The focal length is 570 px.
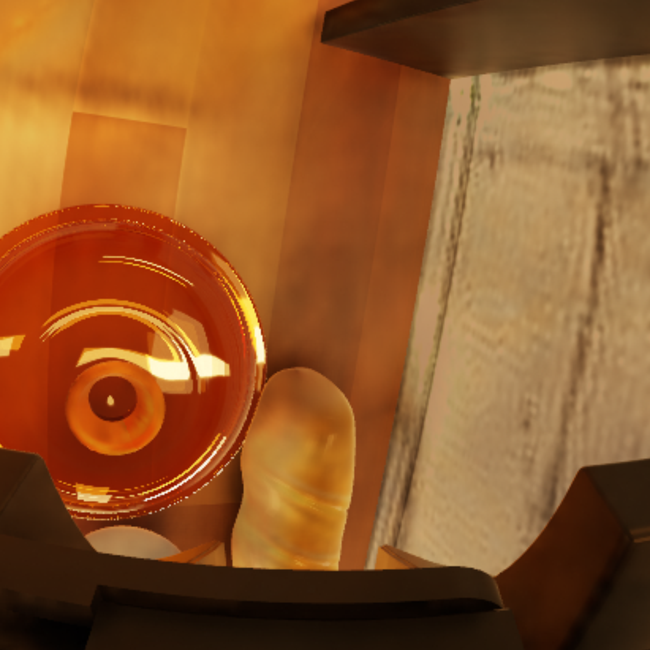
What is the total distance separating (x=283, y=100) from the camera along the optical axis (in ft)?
0.470

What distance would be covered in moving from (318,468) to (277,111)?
9.4cm

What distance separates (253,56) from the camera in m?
0.136

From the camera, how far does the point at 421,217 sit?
0.171 metres

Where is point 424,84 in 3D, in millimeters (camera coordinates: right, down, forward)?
(31, -72, 160)

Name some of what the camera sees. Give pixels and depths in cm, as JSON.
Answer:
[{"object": "transparent amber lid", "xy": [116, 404], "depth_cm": 12.9}]

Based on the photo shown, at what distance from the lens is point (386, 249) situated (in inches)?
6.65

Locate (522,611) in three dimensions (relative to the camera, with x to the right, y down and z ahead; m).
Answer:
(0.023, 0.035, 0.060)

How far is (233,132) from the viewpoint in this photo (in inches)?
5.50

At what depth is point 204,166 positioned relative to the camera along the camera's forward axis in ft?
0.456

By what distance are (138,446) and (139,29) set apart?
100mm

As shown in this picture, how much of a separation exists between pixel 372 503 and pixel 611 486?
0.154 m

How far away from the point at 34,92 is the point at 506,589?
137 millimetres

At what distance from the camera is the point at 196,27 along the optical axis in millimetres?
128

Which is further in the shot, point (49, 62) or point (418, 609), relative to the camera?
point (49, 62)

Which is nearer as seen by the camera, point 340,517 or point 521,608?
point 521,608

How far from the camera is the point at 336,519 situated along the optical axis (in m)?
0.154

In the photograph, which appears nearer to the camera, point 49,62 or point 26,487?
point 26,487
